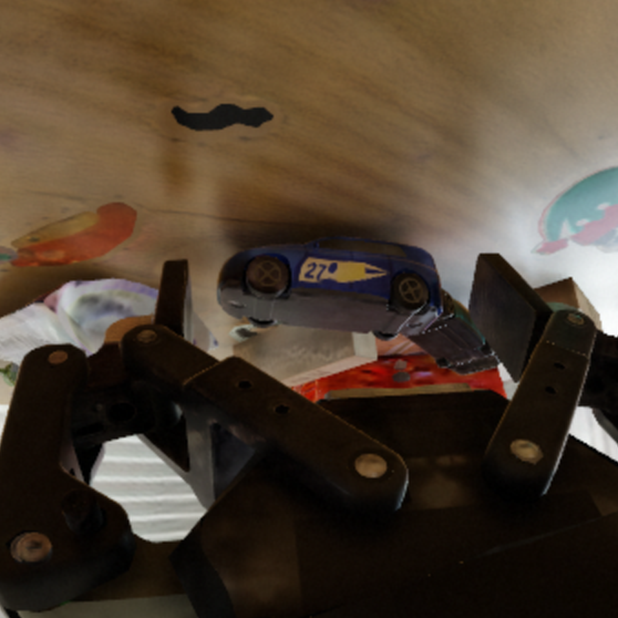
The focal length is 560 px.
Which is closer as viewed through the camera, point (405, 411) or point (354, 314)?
point (405, 411)

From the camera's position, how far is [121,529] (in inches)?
2.81

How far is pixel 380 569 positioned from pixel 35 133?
0.352ft

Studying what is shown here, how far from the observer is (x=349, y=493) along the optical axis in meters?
0.075

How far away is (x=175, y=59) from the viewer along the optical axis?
96 mm

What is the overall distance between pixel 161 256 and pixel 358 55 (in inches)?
3.80

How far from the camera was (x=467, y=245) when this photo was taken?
188 millimetres

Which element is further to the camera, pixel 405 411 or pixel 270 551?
pixel 405 411

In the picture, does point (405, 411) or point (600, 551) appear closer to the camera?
point (600, 551)

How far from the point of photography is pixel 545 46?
0.328 ft

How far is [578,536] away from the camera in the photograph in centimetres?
4.5

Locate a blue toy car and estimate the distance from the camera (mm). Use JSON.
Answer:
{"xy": [352, 274], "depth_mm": 160}

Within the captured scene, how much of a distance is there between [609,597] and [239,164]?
11.7 centimetres

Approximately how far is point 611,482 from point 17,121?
134 mm

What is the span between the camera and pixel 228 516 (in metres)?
0.077

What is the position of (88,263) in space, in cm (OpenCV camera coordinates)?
(-7.0, -1.5, 17.0)

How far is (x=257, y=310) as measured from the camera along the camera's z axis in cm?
17.0

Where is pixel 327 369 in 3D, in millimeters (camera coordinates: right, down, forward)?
(8, 24, 229)
